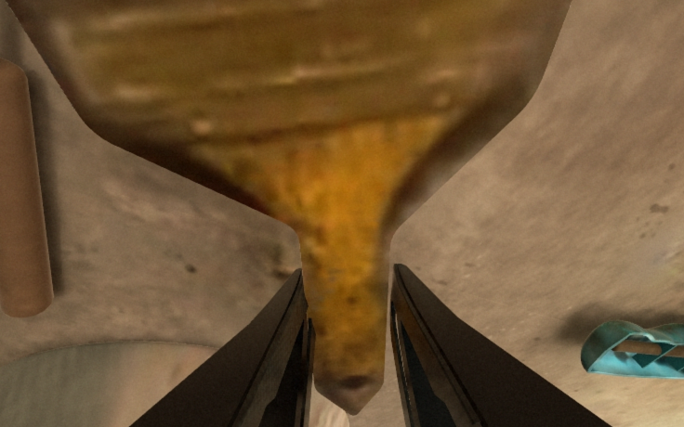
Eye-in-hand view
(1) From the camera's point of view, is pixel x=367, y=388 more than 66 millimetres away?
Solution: yes
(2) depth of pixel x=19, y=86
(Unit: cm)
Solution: 9.4 centimetres from the camera.
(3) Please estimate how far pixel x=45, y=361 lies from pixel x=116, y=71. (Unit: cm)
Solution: About 22.2 centimetres.
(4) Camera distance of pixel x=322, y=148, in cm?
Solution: About 6.3 centimetres.
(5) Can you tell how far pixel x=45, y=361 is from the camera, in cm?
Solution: 17.5 centimetres.
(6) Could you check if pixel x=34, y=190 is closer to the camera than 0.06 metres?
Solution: no
